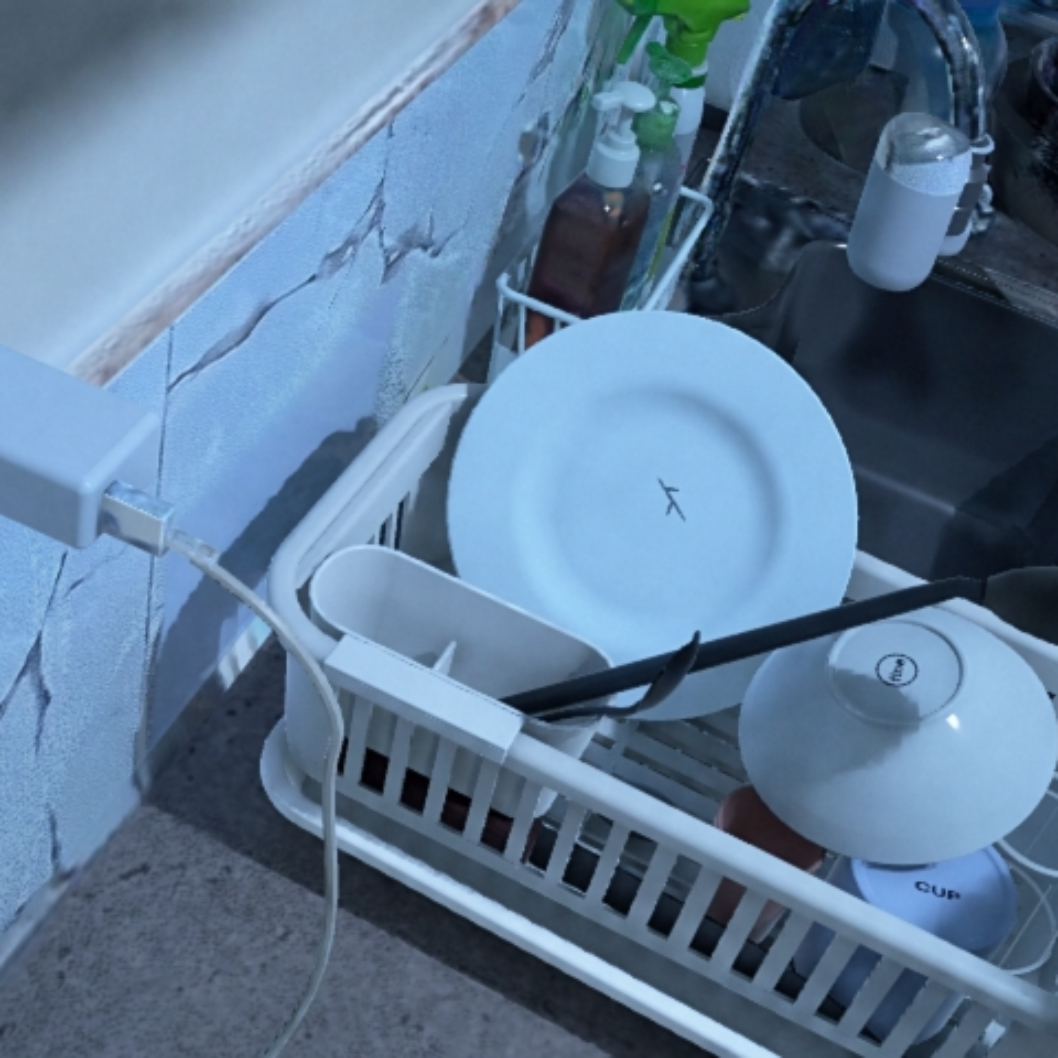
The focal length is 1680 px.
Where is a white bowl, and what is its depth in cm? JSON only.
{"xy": [955, 710], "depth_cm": 75.4}
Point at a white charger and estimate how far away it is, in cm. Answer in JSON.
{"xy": [84, 479], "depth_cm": 42.7}
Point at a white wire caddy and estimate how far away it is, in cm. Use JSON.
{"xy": [503, 344], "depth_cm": 116.6}
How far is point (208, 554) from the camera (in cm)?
43.4
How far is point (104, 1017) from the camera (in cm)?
77.1
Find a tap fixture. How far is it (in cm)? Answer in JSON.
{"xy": [924, 162], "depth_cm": 106.3}
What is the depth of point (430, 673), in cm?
74.5
